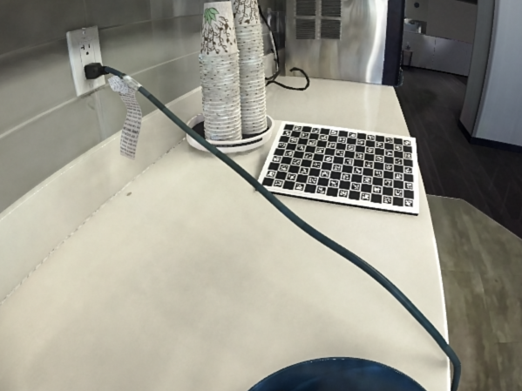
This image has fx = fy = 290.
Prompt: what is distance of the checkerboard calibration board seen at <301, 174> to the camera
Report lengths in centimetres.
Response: 55

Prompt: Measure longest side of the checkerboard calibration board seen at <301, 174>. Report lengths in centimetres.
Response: 30

